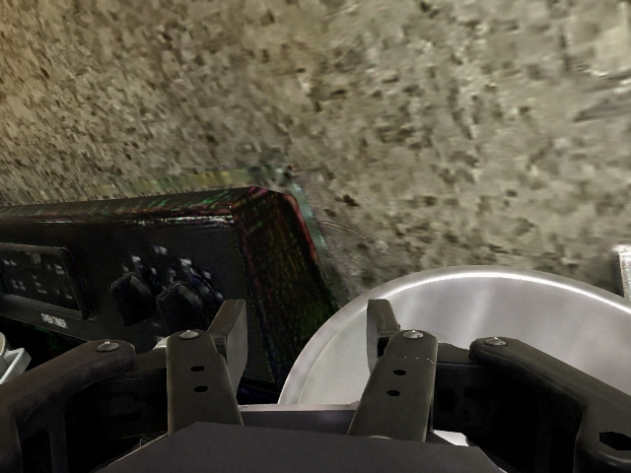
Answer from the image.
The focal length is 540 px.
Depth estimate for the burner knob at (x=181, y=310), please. roughly 42.3 centimeters
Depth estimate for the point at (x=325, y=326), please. roughly 23.9 centimeters
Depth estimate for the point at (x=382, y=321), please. roughly 15.3 centimeters
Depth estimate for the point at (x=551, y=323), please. roughly 27.5 centimeters
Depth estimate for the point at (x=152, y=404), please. roughly 12.9 centimeters
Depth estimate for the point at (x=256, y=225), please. roughly 39.8 centimeters
